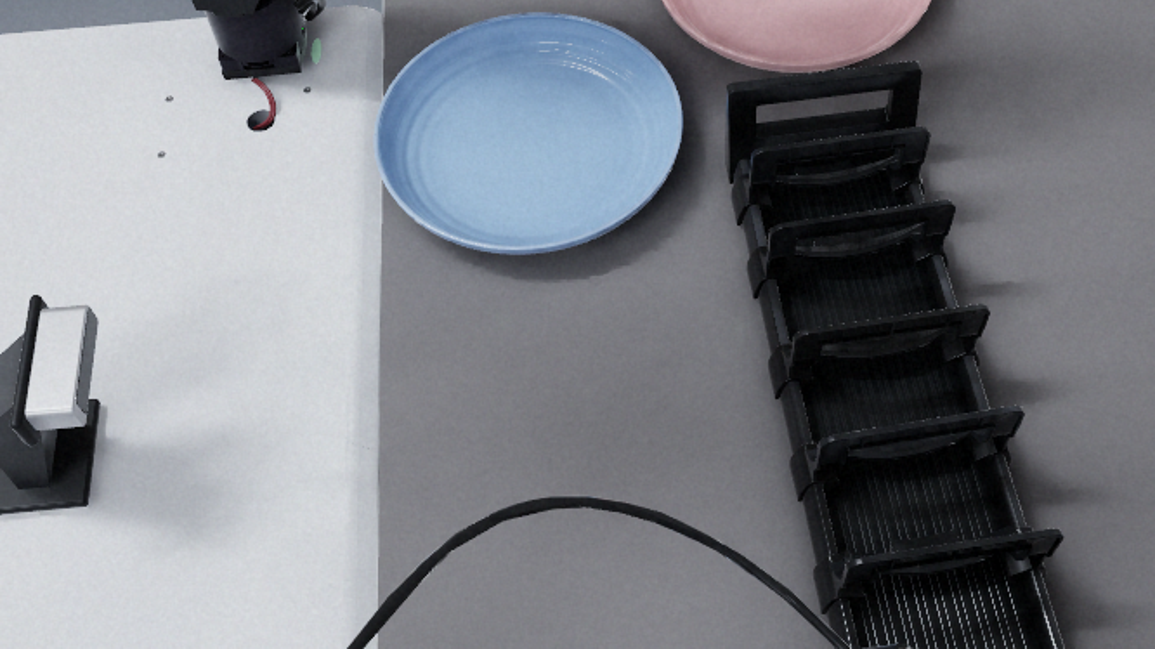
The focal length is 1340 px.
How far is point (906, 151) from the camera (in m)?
0.80
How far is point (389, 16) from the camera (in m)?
0.95
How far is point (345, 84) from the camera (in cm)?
91.5
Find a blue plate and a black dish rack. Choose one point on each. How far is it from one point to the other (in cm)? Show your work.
Blue plate: pixel (564, 98), depth ~ 90.0 cm
Black dish rack: pixel (822, 181), depth ~ 82.8 cm
Gap in the image plane ~ 17.6 cm
Depth gap = 90.0 - 82.8 = 7.2 cm
Straight-line distance = sqrt(gap in the image plane**2 + depth gap**2) = sqrt(17.6**2 + 7.2**2) = 19.0 cm
